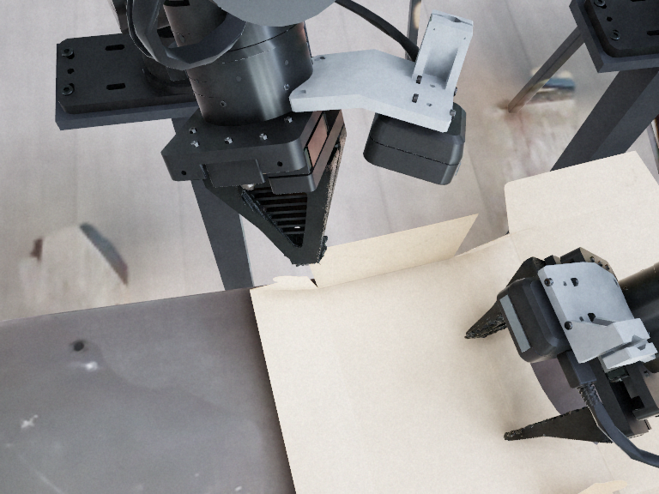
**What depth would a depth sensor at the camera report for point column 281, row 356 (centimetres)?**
~42.2 centimeters

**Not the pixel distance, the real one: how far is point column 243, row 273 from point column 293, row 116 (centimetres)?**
~61.7 centimeters

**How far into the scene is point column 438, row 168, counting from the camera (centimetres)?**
~26.6 centimeters

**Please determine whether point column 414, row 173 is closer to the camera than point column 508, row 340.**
Yep

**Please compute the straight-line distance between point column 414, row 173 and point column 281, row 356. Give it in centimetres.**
~19.9 centimeters

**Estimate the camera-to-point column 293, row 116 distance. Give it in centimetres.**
~27.2 centimeters

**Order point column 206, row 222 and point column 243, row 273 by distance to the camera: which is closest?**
Point column 206, row 222

